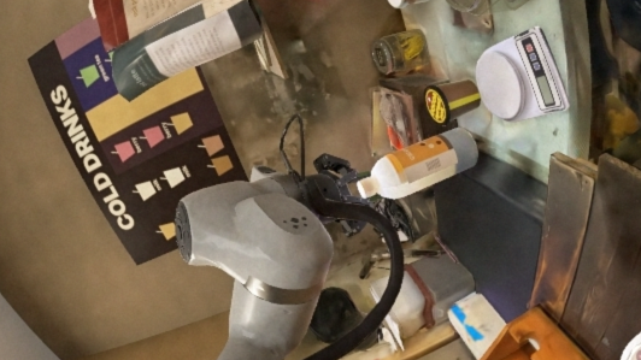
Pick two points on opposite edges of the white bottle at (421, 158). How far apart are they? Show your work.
True size ≈ 7.7 cm
Endpoints: (415, 143), (432, 183)
Apparent size = √((432 − 415)² + (183 − 143)²) = 43 px
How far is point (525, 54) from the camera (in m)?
0.454
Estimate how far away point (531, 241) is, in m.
0.516
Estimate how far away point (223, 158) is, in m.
0.933
